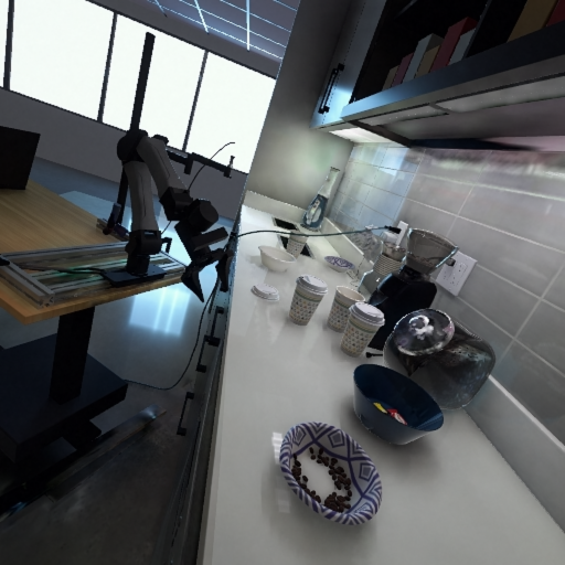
Prompt: For the dark blue bowl at pixel (388, 380) and the white cup lid at pixel (273, 294), whose distance to the camera is larger?
Response: The white cup lid is the more distant one.

Prompt: The cupboard door at pixel (351, 75) or pixel (290, 461), farther from camera?
Response: The cupboard door at pixel (351, 75) is more distant.

Prompt: From where the camera stands, is the white bowl at pixel (276, 264) or the blue patterned bowl at pixel (316, 439) closer?
Response: The closer one is the blue patterned bowl.

Prompt: Is the separation between pixel (24, 195) and the camera under 100 centimeters?
Response: No.

Prompt: How far is pixel (322, 60) from me, looking through this camera?
Response: Around 207.9 centimeters.

Prompt: From this vantage point, how far off is pixel (454, 36)?
Response: It's about 85.2 centimeters away.

Prompt: Which lies at a shorter distance from the camera: pixel (22, 390) or pixel (552, 452)?
Response: It looks like pixel (552, 452) is nearer.

Prompt: How far is pixel (49, 395) from where the picture was taken?
Response: That's 129.0 centimeters.

